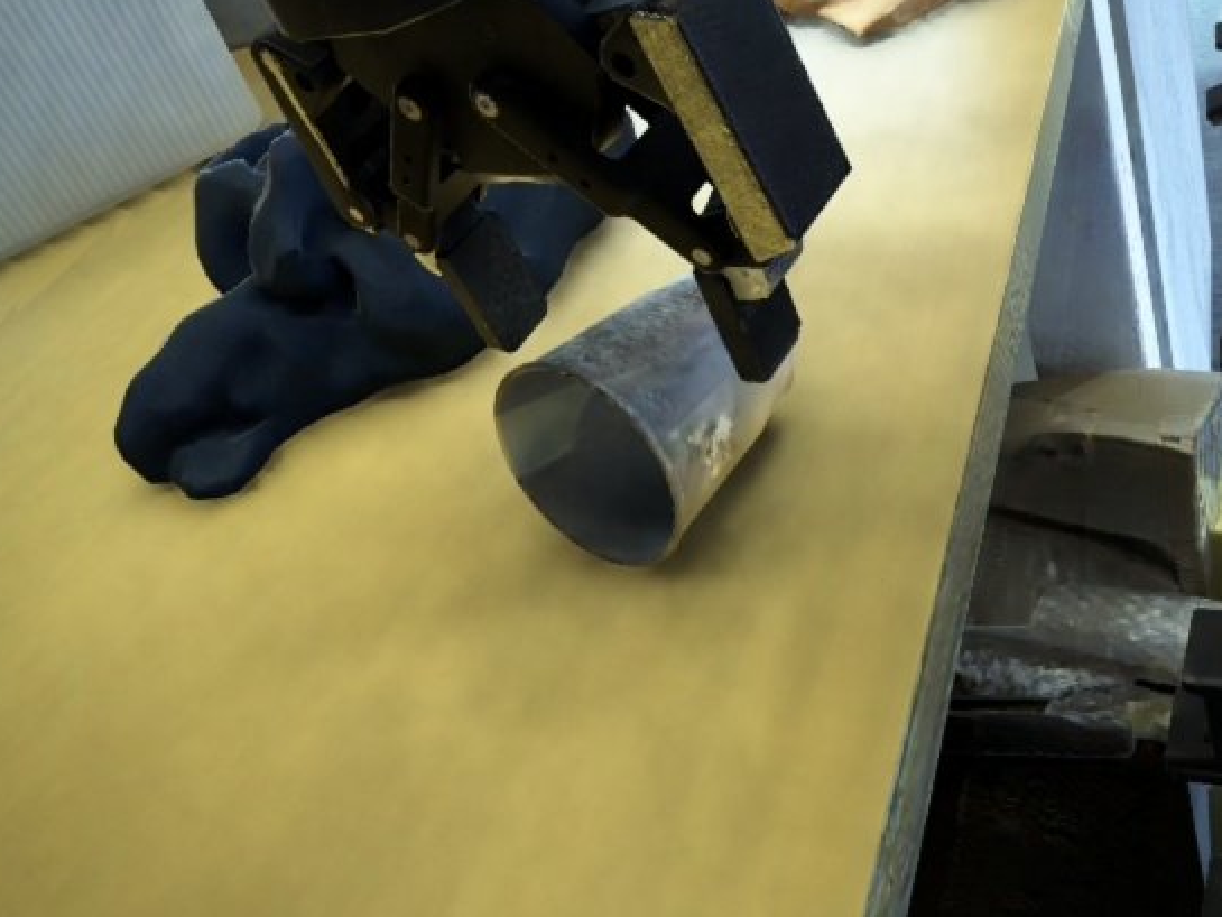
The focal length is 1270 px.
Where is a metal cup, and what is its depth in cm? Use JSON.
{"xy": [619, 415], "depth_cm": 38.7}
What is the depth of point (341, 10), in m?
0.250
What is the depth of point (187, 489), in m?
0.466
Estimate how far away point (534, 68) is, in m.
0.272
